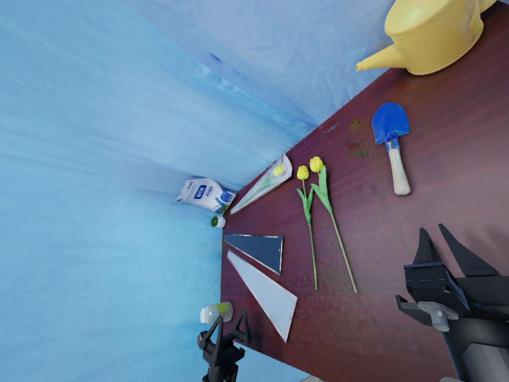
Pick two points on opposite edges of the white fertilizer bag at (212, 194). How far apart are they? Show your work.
Physical size ≈ 25.7 cm
Edge pixels: (181, 189), (233, 199)
Size in pixels = √((233 - 181)² + (199 - 189)²) = 53 px
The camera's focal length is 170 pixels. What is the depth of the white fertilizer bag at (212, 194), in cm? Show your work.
Distance from the camera = focal length × physical size / size in pixels = 170 × 25.7 / 53 = 82.4 cm
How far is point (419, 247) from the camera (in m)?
0.20
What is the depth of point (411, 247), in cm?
28.5
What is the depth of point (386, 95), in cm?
37.6
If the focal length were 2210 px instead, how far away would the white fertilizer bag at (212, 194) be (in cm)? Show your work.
Distance from the camera = focal length × physical size / size in pixels = 2210 × 25.7 / 53 = 1071.6 cm
